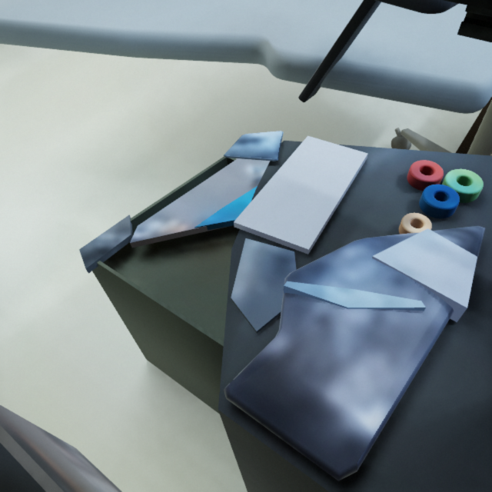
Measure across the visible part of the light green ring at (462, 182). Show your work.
Actual size ≈ 3.8 cm
Opposite edges: (452, 170), (477, 198)
Size in pixels = √((477 − 452)² + (198 − 170)²) = 38 px
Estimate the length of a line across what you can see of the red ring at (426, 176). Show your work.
Actual size ≈ 3.4 cm
Opposite edges: (409, 170), (441, 181)
Size in pixels = √((441 − 409)² + (181 − 170)²) = 34 px
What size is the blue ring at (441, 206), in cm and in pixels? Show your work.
Actual size ≈ 3.6 cm
Opposite edges: (422, 193), (455, 209)
Size in pixels = √((455 − 422)² + (209 − 193)²) = 37 px
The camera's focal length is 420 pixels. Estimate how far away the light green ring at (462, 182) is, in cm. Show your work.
Depth = focal length × actual size ÷ size in pixels = 420 × 3.8 ÷ 38 = 42.0 cm
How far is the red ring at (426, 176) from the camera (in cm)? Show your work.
Depth = focal length × actual size ÷ size in pixels = 420 × 3.4 ÷ 34 = 42.0 cm
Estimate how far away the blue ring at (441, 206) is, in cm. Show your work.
Depth = focal length × actual size ÷ size in pixels = 420 × 3.6 ÷ 37 = 40.9 cm
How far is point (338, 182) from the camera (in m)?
0.456
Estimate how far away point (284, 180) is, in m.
0.464
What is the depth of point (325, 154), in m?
0.486
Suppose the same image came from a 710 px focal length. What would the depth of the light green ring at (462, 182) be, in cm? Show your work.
Depth = focal length × actual size ÷ size in pixels = 710 × 3.8 ÷ 38 = 71.0 cm
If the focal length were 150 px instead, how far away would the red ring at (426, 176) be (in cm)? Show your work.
Depth = focal length × actual size ÷ size in pixels = 150 × 3.4 ÷ 34 = 15.0 cm
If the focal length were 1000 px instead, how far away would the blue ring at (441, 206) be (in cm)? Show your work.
Depth = focal length × actual size ÷ size in pixels = 1000 × 3.6 ÷ 37 = 97.3 cm
